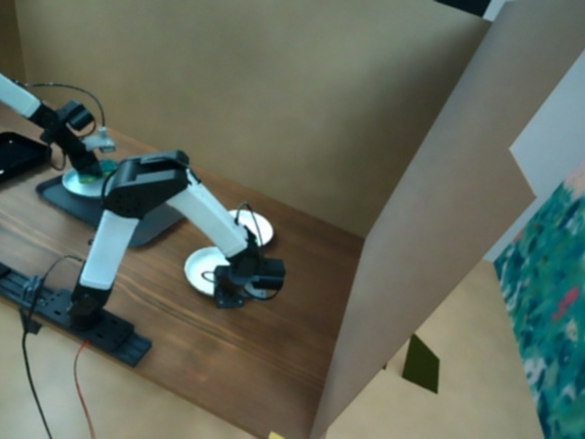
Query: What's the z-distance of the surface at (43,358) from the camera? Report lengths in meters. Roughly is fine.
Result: 1.40 m
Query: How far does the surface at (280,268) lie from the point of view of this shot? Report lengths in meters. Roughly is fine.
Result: 0.76 m
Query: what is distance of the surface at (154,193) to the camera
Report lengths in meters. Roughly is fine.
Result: 0.54 m
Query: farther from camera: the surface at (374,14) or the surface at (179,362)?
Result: the surface at (374,14)
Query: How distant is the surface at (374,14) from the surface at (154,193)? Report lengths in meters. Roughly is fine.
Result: 0.82 m
